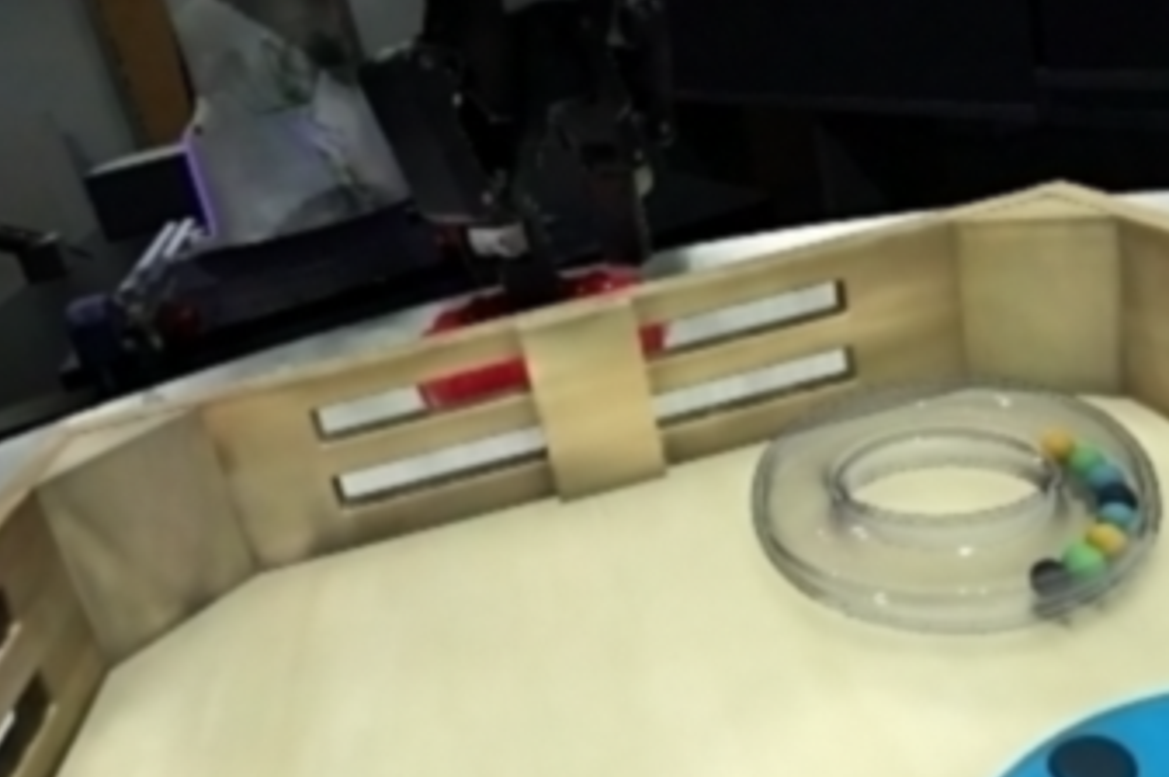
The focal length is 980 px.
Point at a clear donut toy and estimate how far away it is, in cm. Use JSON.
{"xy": [813, 463], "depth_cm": 21.7}
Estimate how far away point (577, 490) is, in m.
0.265
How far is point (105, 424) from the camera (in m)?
0.247
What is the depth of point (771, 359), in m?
0.269
